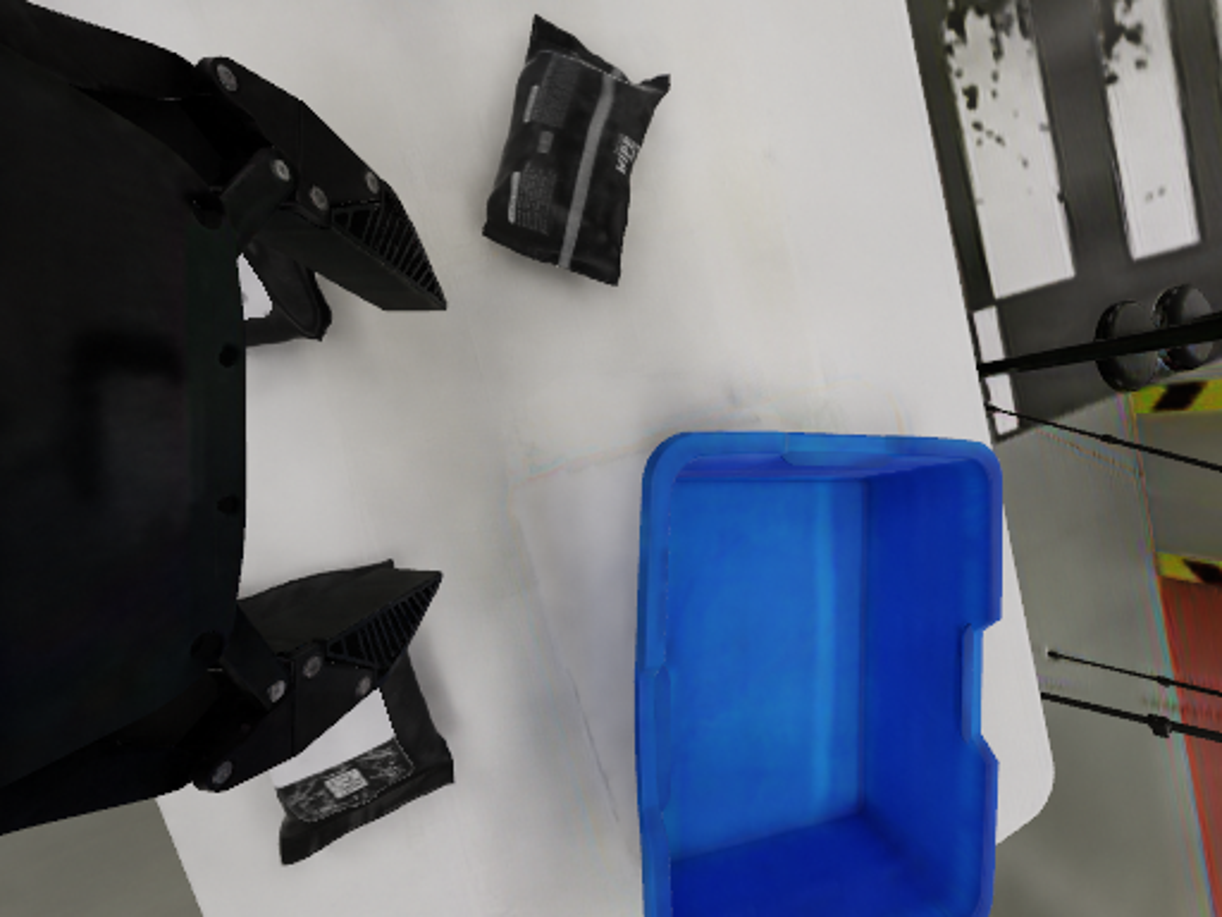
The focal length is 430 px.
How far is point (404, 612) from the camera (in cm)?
14.3
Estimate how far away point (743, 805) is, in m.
0.313
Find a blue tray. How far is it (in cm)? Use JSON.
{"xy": [841, 645], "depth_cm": 33.4}
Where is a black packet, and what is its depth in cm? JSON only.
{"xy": [550, 182], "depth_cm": 23.7}
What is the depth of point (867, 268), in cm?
33.8
